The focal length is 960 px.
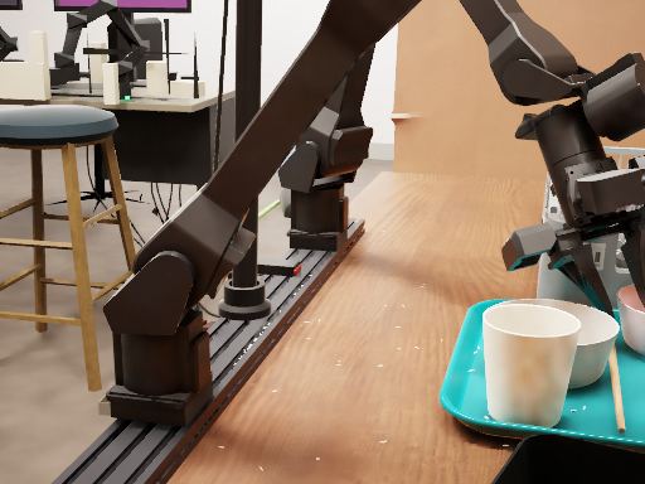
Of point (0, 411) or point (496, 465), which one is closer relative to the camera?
point (496, 465)

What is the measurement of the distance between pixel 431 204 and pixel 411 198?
0.051 m

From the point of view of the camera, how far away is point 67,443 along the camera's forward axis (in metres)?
2.325

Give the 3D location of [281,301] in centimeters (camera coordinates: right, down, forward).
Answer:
(-4.3, 6.2, 100.1)

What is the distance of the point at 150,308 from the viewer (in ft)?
2.260

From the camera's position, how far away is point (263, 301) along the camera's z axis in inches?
37.87

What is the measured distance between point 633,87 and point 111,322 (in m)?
0.505

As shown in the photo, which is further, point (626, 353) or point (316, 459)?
point (626, 353)

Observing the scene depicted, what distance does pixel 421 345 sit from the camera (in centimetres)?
94.0

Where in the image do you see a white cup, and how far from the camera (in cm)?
(532, 382), 73.3 cm

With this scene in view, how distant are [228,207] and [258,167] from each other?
0.037 metres

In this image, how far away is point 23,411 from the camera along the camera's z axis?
2.489 meters

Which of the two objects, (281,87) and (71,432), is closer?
(281,87)

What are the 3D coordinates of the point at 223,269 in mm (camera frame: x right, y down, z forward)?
(-71, 19, 686)

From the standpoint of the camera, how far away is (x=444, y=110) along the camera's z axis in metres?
1.707

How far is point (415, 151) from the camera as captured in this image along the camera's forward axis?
173.9 centimetres

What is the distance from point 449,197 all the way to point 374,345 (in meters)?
0.669

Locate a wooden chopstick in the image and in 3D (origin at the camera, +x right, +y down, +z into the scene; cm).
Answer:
(611, 359), at (26.5, 10.8, 87.9)

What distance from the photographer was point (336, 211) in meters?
1.181
